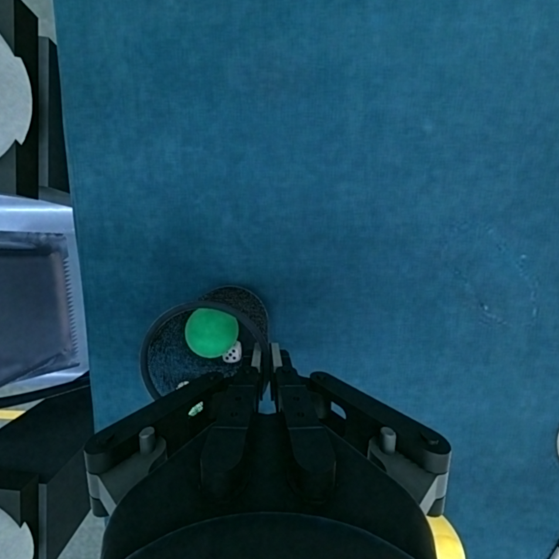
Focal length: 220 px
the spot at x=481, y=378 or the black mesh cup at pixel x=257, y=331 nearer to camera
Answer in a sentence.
When the spot at x=481, y=378 and the black mesh cup at pixel x=257, y=331 are compared by distance to the camera, the closer is the black mesh cup at pixel x=257, y=331.
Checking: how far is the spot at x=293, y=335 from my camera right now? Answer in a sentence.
From the viewpoint of this photo, the spot at x=293, y=335 is 0.251 metres away.
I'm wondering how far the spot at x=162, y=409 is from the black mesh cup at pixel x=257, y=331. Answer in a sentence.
distance from the black mesh cup at pixel x=257, y=331 to the spot at x=162, y=409 is roughly 0.067 metres
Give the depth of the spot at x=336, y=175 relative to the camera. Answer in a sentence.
The range from the camera to the spot at x=336, y=175 is 0.237 metres.
